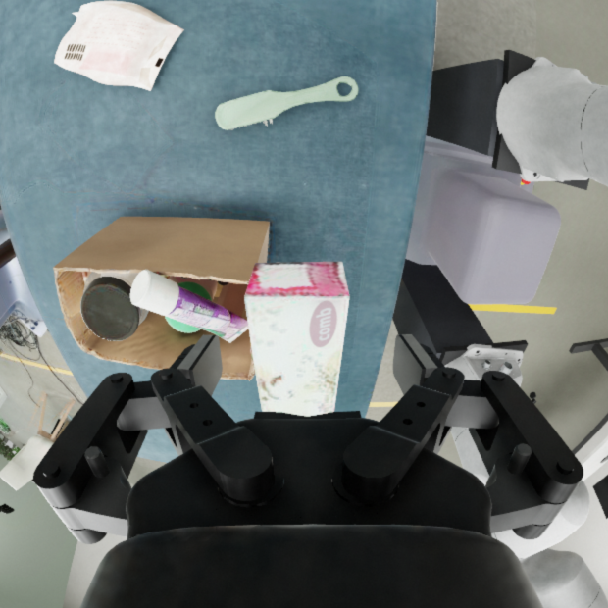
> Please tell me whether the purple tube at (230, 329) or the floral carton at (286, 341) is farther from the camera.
the purple tube
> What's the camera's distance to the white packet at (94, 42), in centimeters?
21.4 cm
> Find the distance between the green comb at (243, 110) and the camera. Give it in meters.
0.295 m
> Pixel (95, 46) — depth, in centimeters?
21.8 cm
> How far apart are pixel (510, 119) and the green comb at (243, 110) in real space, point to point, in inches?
12.8 in
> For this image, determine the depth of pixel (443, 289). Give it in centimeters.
71.9 cm
